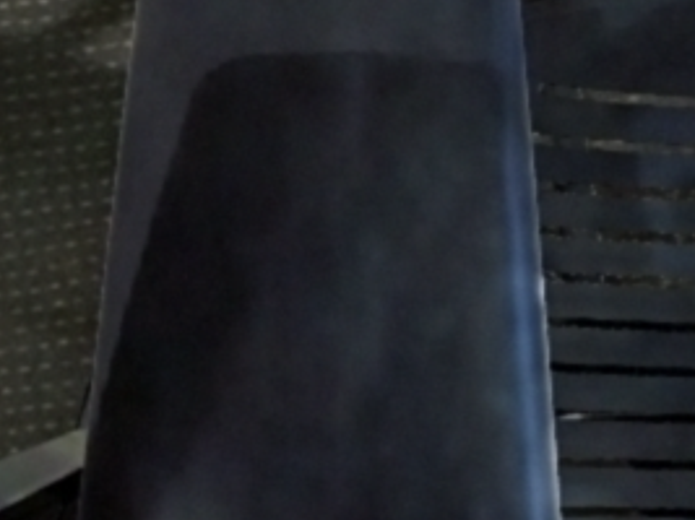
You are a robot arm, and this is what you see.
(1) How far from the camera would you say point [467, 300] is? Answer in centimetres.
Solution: It's roughly 7.0 cm from the lens.
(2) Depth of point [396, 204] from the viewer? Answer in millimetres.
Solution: Roughly 72 mm from the viewpoint.
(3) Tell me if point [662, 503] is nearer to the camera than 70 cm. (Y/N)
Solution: Y
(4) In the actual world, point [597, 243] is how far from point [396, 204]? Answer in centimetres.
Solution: approx 33.7 cm
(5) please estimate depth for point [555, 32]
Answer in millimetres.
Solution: It's about 371 mm away.
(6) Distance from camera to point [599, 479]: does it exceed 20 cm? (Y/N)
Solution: Y
